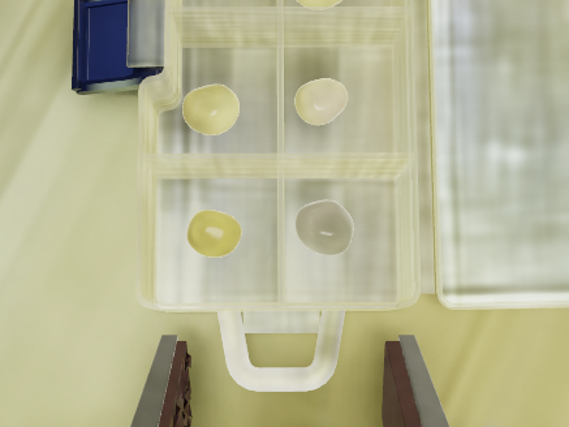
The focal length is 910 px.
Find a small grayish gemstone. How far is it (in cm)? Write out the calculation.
Position in the image: (327, 223)
Opposite edges: (295, 227), (353, 227)
Span in the image = 353 - 295 = 58 px
Real span ~ 1.4 cm
Depth = focal length * real span / span in the image = 910 * 1.4 / 58 = 22.0 cm
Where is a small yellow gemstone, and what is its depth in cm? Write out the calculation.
Position in the image: (223, 232)
Opposite edges: (190, 222), (236, 245)
Span in the image = sqrt((236 - 190)**2 + (245 - 222)**2) = 51 px
Real span ~ 1.3 cm
Depth = focal length * real span / span in the image = 910 * 1.3 / 51 = 23.2 cm
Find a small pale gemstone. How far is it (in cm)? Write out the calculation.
Position in the image: (323, 106)
Opposite edges: (294, 101), (347, 101)
Span in the image = 347 - 294 = 53 px
Real span ~ 1.3 cm
Depth = focal length * real span / span in the image = 910 * 1.3 / 53 = 22.3 cm
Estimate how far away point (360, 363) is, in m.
0.225
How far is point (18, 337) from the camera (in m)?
0.225
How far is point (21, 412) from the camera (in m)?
0.223
